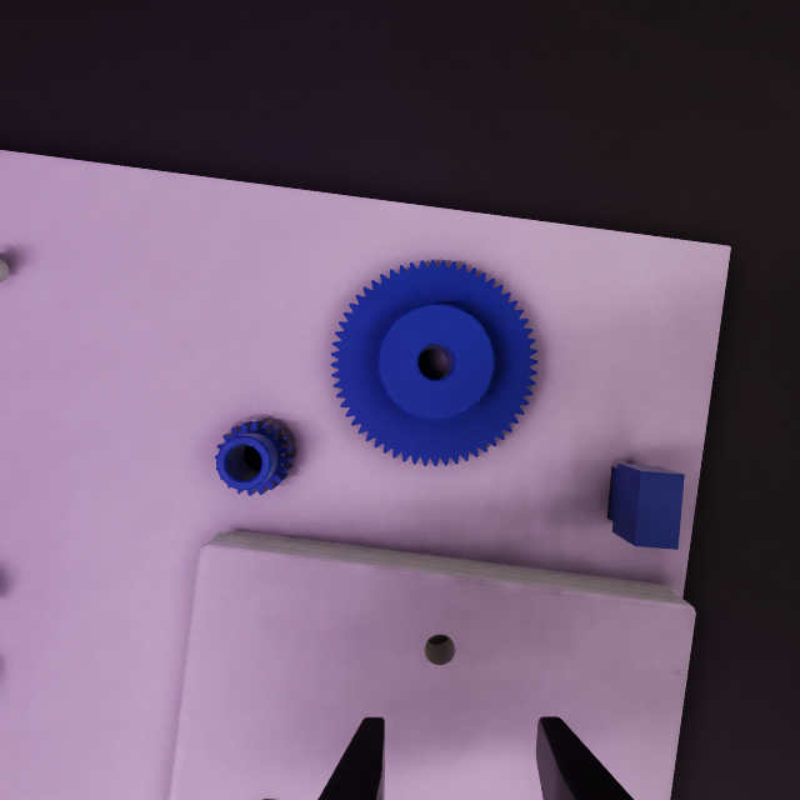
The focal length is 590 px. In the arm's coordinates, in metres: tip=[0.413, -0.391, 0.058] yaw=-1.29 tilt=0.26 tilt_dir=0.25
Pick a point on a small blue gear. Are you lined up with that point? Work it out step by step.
Small blue gear: pixel (236, 466)
Going straight down, the gripper lands at: (438, 621)
Offset right in the image ≈ -0.061 m
Offset up in the image ≈ 0.046 m
Image right, in the arm's axes = (cos(yaw), sin(yaw)) = (cos(-1.29), sin(-1.29)) = (0.277, -0.961)
Image up, in the arm's axes = (-sin(yaw), cos(yaw)) = (0.961, 0.277)
Move = offset right · image right + offset up · image up = -0.061 · (0.277, -0.961) + 0.046 · (0.961, 0.277) = (0.027, 0.071) m
Goal = tip + move = (0.413, -0.391) + (0.027, 0.071) = (0.440, -0.320) m
Length of the move = √(0.027² + 0.071²) = 0.076 m
Lined up (within 0.02 m)? 0.076 ≥ 0.02, so no
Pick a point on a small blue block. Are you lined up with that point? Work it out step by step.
Small blue block: pixel (659, 503)
Going straight down, the gripper lands at: (438, 621)
Offset right in the image ≈ 0.060 m
Offset up in the image ≈ 0.037 m
Image right, in the arm's axes = (cos(yaw), sin(yaw)) = (cos(-1.29), sin(-1.29)) = (0.277, -0.961)
Image up, in the arm's axes = (-sin(yaw), cos(yaw)) = (0.961, 0.277)
Move = offset right · image right + offset up · image up = 0.060 · (0.277, -0.961) + 0.037 · (0.961, 0.277) = (0.052, -0.047) m
Goal = tip + move = (0.413, -0.391) + (0.052, -0.047) = (0.465, -0.438) m
Length of the move = √(0.052² + (-0.047)²) = 0.070 m
Lined up (within 0.02 m)? 0.070 ≥ 0.02, so no
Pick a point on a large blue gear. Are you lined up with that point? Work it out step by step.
Large blue gear: pixel (440, 418)
Going straight down, the gripper lands at: (438, 621)
Offset right in the image ≈ 0.000 m
Offset up in the image ≈ 0.060 m
Image right, in the arm's axes = (cos(yaw), sin(yaw)) = (cos(-1.29), sin(-1.29)) = (0.277, -0.961)
Image up, in the arm's axes = (-sin(yaw), cos(yaw)) = (0.961, 0.277)
Move = offset right · image right + offset up · image up = 0.000 · (0.277, -0.961) + 0.060 · (0.961, 0.277) = (0.058, 0.017) m
Goal = tip + move = (0.413, -0.391) + (0.058, 0.017) = (0.471, -0.374) m
Length of the move = √(0.058² + 0.017²) = 0.060 m
Lined up (within 0.02 m)? 0.060 ≥ 0.02, so no
